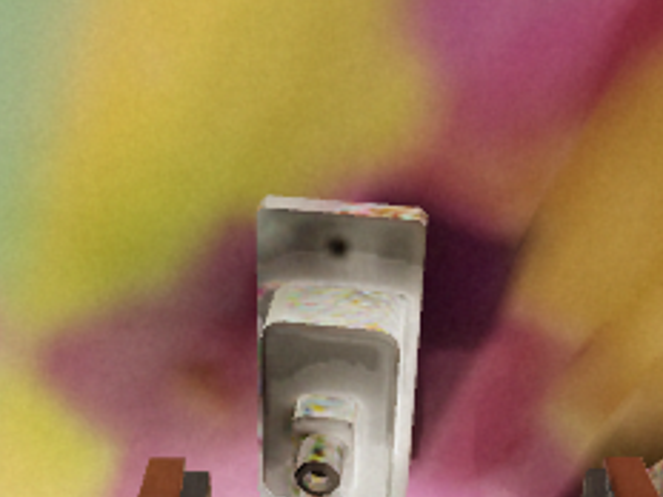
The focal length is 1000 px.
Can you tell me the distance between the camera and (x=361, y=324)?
0.14 m

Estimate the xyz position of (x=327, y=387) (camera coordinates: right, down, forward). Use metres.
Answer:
(-0.001, 0.018, 0.140)

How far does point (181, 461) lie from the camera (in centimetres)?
12.1

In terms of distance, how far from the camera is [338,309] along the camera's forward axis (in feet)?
0.46

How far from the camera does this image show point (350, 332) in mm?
136

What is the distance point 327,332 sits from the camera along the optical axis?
5.34 inches

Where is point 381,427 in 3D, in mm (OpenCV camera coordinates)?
(7, 24, 143)

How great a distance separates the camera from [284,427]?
5.71 inches

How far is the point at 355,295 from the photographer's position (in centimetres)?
14.2

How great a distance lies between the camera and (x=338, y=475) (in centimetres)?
13.5

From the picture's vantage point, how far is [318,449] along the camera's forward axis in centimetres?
13.6
